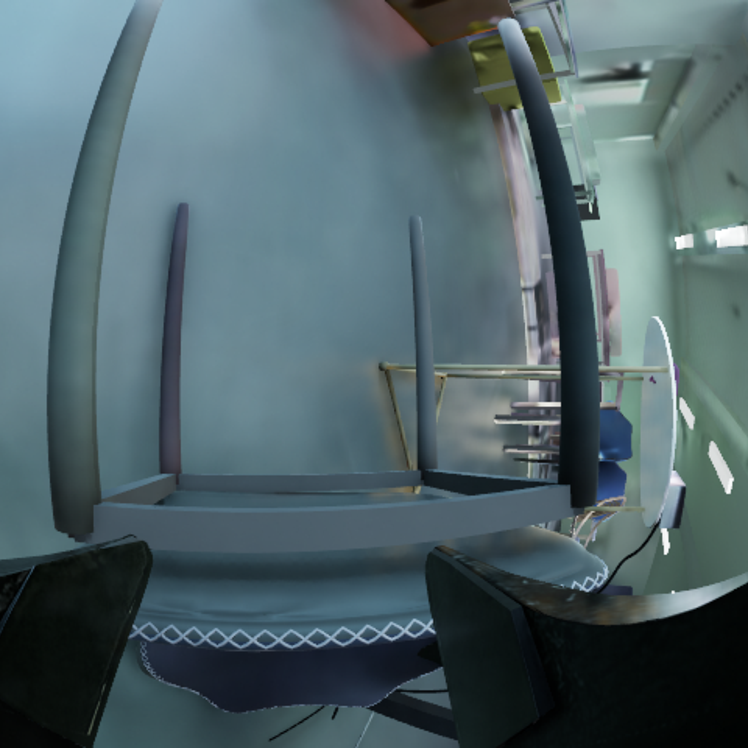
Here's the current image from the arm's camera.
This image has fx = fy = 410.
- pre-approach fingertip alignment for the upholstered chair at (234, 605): left: 3.1 cm and down: 8.7 cm
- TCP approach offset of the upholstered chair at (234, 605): 2.6 cm
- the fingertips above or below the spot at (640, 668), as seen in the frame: above
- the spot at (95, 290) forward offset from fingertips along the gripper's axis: 10.6 cm
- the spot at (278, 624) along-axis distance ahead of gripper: 1.8 cm
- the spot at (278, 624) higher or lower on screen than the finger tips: lower
